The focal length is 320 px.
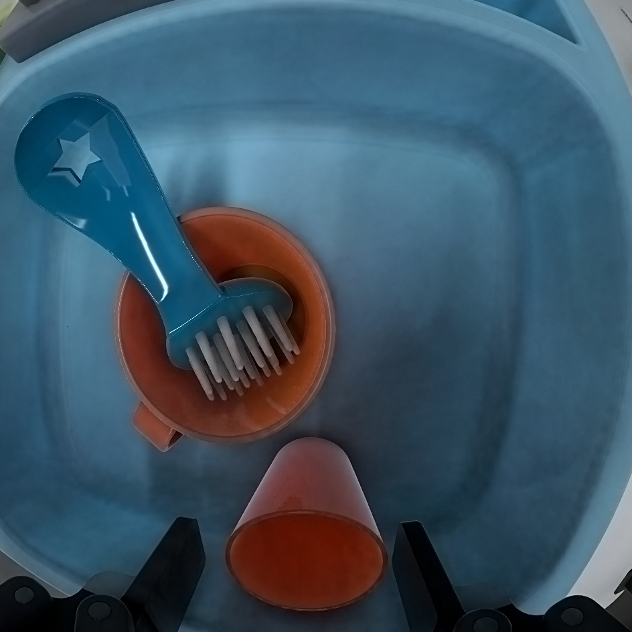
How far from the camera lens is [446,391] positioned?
0.111 meters

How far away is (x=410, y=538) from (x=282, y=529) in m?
0.048

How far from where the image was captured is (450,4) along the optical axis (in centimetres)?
4.7

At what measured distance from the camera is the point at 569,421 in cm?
6.8

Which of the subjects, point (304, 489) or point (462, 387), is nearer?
point (304, 489)

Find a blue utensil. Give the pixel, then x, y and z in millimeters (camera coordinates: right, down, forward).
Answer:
(248, 315), at (-17, 0, 78)

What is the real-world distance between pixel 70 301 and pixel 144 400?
3.19 inches

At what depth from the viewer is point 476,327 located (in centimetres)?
11.0

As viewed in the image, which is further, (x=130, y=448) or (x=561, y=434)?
(x=130, y=448)

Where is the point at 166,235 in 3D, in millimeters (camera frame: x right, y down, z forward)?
(-36, -19, 68)

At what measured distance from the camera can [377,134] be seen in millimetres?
106

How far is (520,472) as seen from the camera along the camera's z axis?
86 millimetres

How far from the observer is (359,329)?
112 mm

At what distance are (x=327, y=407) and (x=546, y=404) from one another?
78 mm

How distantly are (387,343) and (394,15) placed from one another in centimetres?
10.3

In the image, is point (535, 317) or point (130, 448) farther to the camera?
point (130, 448)

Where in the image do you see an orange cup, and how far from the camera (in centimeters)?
[303,501], 6.4 centimeters

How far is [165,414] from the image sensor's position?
73 millimetres

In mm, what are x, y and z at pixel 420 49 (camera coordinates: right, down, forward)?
(28, -73, 61)
